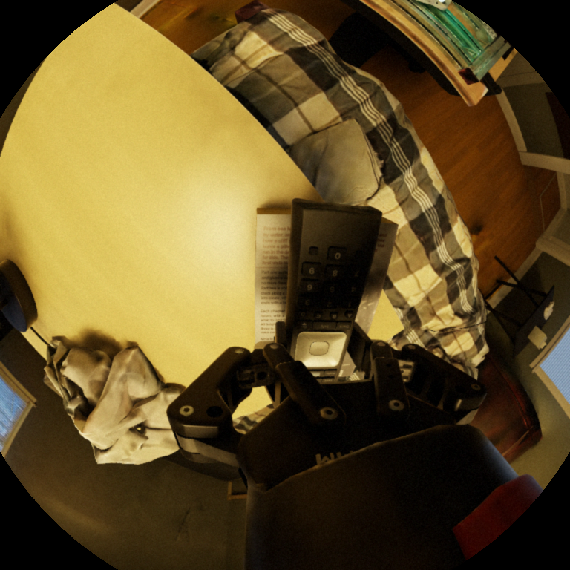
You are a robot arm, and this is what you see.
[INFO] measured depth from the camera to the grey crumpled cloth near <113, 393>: 7.2 in
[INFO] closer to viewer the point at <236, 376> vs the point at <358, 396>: the point at <358, 396>
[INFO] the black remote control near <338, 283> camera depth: 4.9 in
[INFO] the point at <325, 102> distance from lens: 16.2 in
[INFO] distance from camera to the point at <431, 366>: 3.8 in
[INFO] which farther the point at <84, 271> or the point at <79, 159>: the point at <84, 271>
